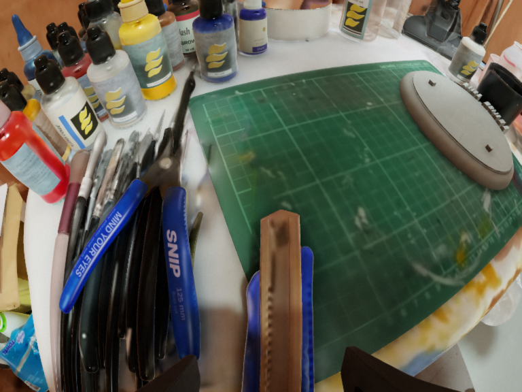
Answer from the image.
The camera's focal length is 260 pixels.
Query: left or right for the blue handled nippers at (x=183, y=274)
Result: left
Query: Does the end effector have to travel left to line up with the white paint bottle at (x=73, y=117)? Write 1 for yes and 0 for no.
Result: 1
Query: Could you estimate how far point (x=376, y=311) is from the fingertips of the gripper in centimeters? Roughly is fine.
Result: 7 cm
Query: Which way should the end effector shift to line up with the black brush at (x=145, y=367), left or right?
Result: left
Query: how much left or right till im lined up with the small ink bottle at (x=252, y=17)
(Unit: centimeters) Roughly is fine.
Result: left: 1 cm
Query: What's the range from the camera to the white paint bottle at (x=73, y=117) in centimeters? Roughly is fine.
Result: 15 cm
